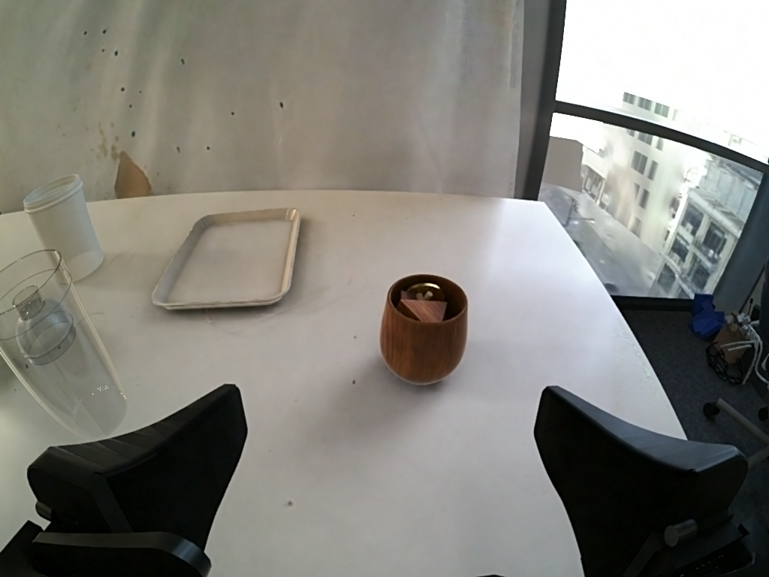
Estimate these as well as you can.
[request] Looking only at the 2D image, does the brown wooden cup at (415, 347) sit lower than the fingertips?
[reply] No.
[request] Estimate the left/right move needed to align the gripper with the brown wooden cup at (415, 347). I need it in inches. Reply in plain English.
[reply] The lateral move that lines the hand up with the brown wooden cup at (415, 347) is 0.8 inches to the right.
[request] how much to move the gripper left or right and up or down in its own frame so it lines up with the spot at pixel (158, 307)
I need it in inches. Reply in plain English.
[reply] To center the spot at pixel (158, 307) on the tool axis, the gripper moves 10.9 inches to the left and 2.2 inches down.
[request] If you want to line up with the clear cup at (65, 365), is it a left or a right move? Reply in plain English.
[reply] Relative to my fingers, the clear cup at (65, 365) is on my left.
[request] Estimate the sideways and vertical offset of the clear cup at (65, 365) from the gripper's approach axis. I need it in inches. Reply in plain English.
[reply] Aligning the claw with the clear cup at (65, 365) in the end effector's frame takes 9.2 inches to the left and 1.4 inches down.
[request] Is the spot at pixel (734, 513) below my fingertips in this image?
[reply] Yes.
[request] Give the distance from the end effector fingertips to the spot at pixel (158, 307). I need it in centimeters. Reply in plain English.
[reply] The gap between the jaw tips and the spot at pixel (158, 307) is about 39.7 centimeters.
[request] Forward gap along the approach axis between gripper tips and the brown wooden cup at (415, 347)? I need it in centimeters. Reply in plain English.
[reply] Moving straight along its axis, the tool tip reaches the level of the brown wooden cup at (415, 347) after 16.2 centimeters.
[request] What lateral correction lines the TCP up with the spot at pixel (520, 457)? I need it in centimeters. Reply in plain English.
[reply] Taken left-right from the claw, the spot at pixel (520, 457) is located 10.5 centimeters to the right.
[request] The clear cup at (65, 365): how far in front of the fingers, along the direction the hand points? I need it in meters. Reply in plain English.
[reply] Measured along the approach axis, the fingertips are short of the clear cup at (65, 365) by 0.076 meters.
